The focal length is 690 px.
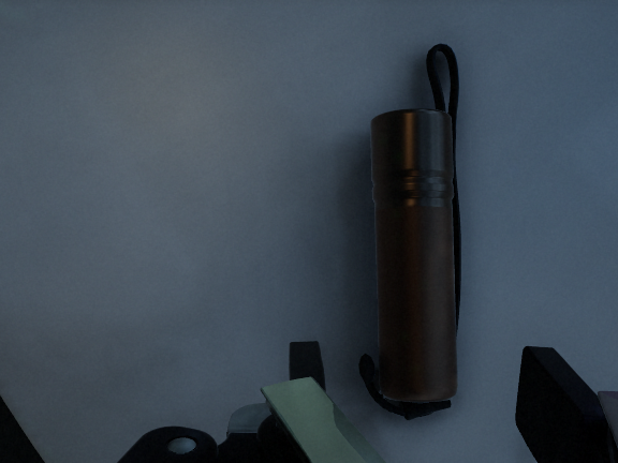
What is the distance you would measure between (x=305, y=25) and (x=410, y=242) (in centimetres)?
9.1

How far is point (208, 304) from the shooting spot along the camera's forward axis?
0.777ft

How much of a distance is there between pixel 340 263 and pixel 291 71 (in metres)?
0.071

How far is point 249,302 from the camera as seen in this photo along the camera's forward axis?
23.7 centimetres

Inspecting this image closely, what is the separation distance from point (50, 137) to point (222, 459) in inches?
6.41

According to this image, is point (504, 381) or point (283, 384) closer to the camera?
point (283, 384)

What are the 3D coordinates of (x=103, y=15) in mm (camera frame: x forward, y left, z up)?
(247, 74, 78)

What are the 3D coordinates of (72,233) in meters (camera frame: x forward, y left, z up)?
(0.239, 0.083, -0.001)

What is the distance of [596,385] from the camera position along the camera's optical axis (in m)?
0.234

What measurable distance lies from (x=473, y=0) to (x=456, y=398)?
141 mm

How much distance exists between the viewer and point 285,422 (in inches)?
4.21

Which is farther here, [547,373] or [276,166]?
[276,166]

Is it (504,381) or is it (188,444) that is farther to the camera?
(504,381)

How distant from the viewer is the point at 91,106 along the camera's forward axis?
24.4 centimetres

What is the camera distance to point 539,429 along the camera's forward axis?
151 mm

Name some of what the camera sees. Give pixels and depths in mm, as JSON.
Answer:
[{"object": "flashlight", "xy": [420, 349], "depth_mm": 210}]

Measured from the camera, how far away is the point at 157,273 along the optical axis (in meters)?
0.238

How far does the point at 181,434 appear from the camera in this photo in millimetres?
117
